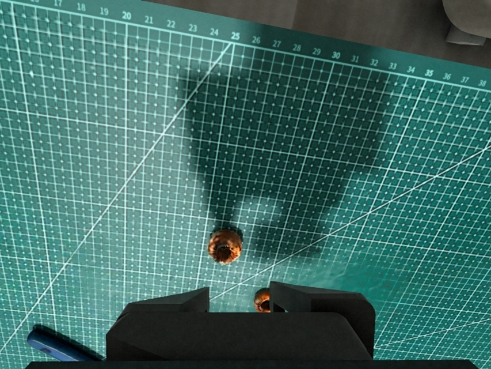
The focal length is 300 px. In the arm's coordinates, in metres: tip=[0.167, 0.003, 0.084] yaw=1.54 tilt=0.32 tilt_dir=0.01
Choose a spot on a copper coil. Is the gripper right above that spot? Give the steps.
Copper coil: at (232, 238)
Where the gripper would land: (237, 254)
Error right in the image ≈ -0.004 m
Error up in the image ≈ 0.019 m
Image right, in the arm's axes = (cos(yaw), sin(yaw)) = (cos(1.54), sin(1.54)) = (0.031, 1.000)
Image up, in the arm's axes = (-sin(yaw), cos(yaw)) = (-1.000, 0.031)
Move = error right × image right + error up × image up = -0.004 × (0.031, 1.000) + 0.019 × (-1.000, 0.031) = (-0.019, -0.003) m
Goal = tip + move = (0.167, 0.003) + (-0.019, -0.003) = (0.148, 0.000) m
Length of the move = √((-0.019)² + (-0.003)²) = 0.019 m
Lined up (within 0.02 m)? 0.019 < 0.02, so yes
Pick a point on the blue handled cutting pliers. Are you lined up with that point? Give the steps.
Blue handled cutting pliers: at (46, 342)
Where the gripper would land: (237, 254)
Error right in the image ≈ -0.140 m
Error up in the image ≈ -0.072 m
Image right, in the arm's axes = (cos(yaw), sin(yaw)) = (cos(1.54), sin(1.54)) = (0.031, 1.000)
Image up, in the arm's axes = (-sin(yaw), cos(yaw)) = (-1.000, 0.031)
Move = error right × image right + error up × image up = -0.140 × (0.031, 1.000) + (-0.072) × (-1.000, 0.031) = (0.068, -0.142) m
Goal = tip + move = (0.167, 0.003) + (0.068, -0.142) = (0.235, -0.139) m
Length of the move = √(0.068² + (-0.142)²) = 0.157 m
Lined up (within 0.02 m)? 0.157 ≥ 0.02, so no
